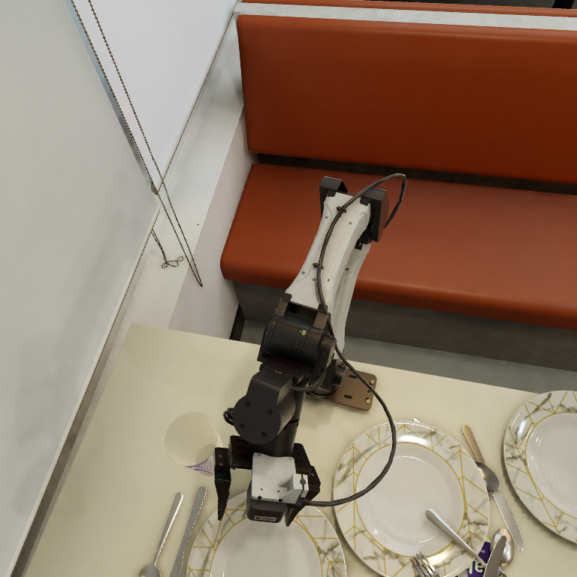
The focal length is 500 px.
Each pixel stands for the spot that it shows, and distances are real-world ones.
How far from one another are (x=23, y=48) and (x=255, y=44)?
85.2cm

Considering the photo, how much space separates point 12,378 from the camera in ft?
2.257

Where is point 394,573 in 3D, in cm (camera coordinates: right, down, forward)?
(16.4, 44.0, 76.7)

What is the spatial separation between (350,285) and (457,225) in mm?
861

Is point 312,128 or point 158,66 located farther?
point 312,128

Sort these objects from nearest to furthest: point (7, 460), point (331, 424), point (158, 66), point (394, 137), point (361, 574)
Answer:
point (7, 460), point (361, 574), point (331, 424), point (158, 66), point (394, 137)

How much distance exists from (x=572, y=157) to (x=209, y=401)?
119.7 cm

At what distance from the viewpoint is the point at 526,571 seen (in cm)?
77.4

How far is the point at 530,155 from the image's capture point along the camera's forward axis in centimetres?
141.5

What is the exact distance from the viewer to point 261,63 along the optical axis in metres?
1.396

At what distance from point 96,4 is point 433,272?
104.5 cm

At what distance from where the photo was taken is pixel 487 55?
125.4 centimetres

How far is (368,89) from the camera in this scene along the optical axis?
137.8 cm

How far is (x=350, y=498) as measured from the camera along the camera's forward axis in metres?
0.596

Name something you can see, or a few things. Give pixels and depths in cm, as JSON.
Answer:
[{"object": "silver spoon", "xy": [178, 497], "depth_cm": 86.5}, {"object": "silver knife", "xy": [496, 563], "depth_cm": 76.7}, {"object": "clear ribbed glass", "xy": [194, 441], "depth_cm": 87.0}]

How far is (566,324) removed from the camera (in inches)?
54.36

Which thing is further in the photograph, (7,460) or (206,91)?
(206,91)

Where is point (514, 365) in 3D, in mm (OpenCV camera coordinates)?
(781, 266, 1718)
